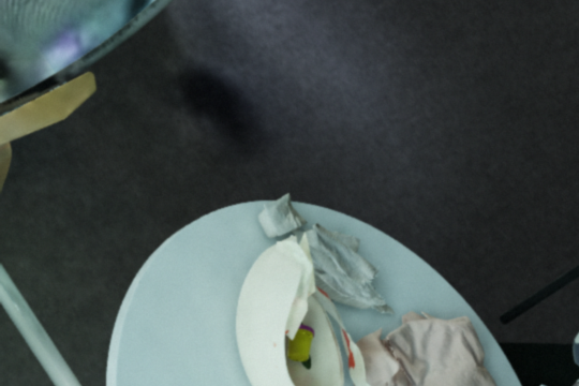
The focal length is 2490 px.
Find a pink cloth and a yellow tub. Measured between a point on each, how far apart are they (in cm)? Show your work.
Pink cloth: pixel (435, 380), depth ~ 474.4 cm
Yellow tub: pixel (294, 351), depth ~ 453.0 cm
Difference across the image ~ 26.5 cm
Depth difference = 474.4 - 453.0 = 21.4 cm
Straight-line distance = sqrt(difference across the image**2 + depth difference**2) = sqrt(26.5**2 + 21.4**2) = 34.1 cm
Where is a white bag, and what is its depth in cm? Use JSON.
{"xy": [284, 384], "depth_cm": 439.6}
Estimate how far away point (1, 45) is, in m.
4.810
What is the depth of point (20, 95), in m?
4.768
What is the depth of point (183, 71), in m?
5.759
